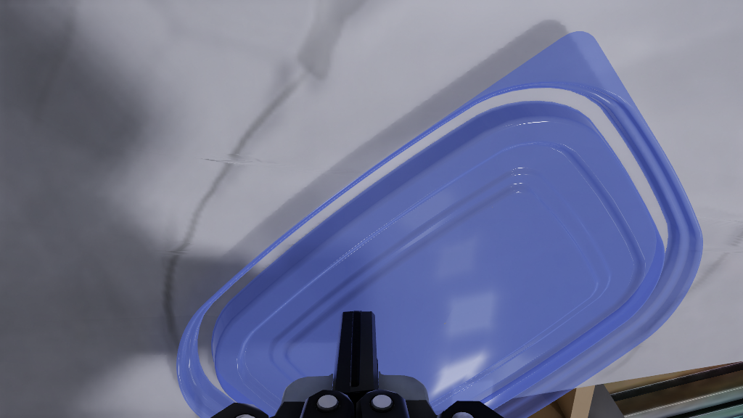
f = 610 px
Operator: For alignment with the spot at pixel column 624, row 145, how much vertical motion in the tool frame does the gripper need? Reply in plain English.
Robot: The up/down move of the end effector in its own frame that lines it up with the spot at pixel column 624, row 145 is 5.6 centimeters up.
Operator: L/R offset to the spot at pixel column 624, row 145 from the tips? Reply in plain English.
Robot: In the left-right direction, the spot at pixel column 624, row 145 is displaced from the claw by 7.8 centimeters to the right.
Operator: In a straight line, how far is the spot at pixel column 693, row 347 from the fingertips? Reply in plain English.
Robot: The spot at pixel column 693, row 347 is located 13.5 centimeters from the end effector's fingertips.
Operator: Compute the x-y correction (tool frame, no approach) needed to point the gripper at the spot at pixel column 709, row 27. Reply in plain English.
Robot: Depth aside, aligning with the spot at pixel column 709, row 27 needs a move of 9.4 centimeters to the right and 9.0 centimeters up.
Operator: Given the gripper's current pointing direction, how far ahead of the fingertips is the spot at pixel column 709, row 27? Reply in plain English.
Robot: Moving straight along its axis, the tool tip reaches the level of the spot at pixel column 709, row 27 after 1.3 centimeters.
Operator: how far do the fingers have to go forward to get to the spot at pixel column 624, row 145
Reply in plain English.
Robot: For the fingertips to be even with the spot at pixel column 624, row 145, the arm must advance 1.6 centimeters.
